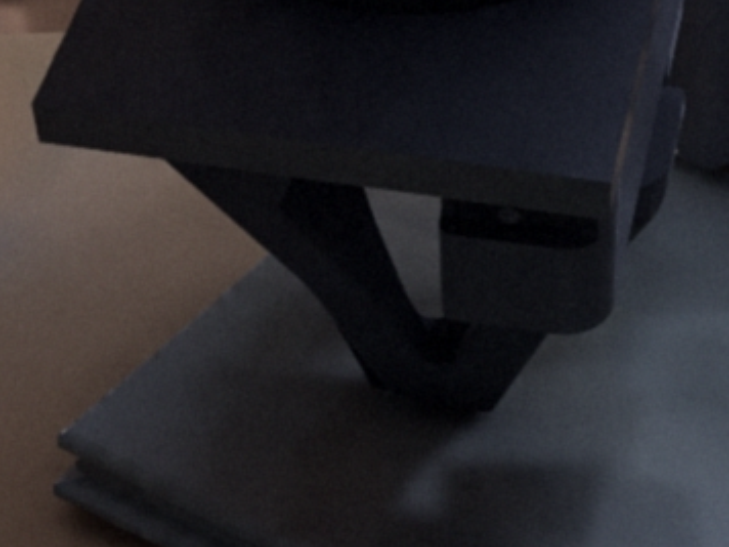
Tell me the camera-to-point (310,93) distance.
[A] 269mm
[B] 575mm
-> A
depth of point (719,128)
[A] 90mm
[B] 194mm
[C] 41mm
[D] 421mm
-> D
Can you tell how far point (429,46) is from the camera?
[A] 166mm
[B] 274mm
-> B
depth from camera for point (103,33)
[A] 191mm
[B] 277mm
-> B
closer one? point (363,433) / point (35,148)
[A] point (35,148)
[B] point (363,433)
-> B
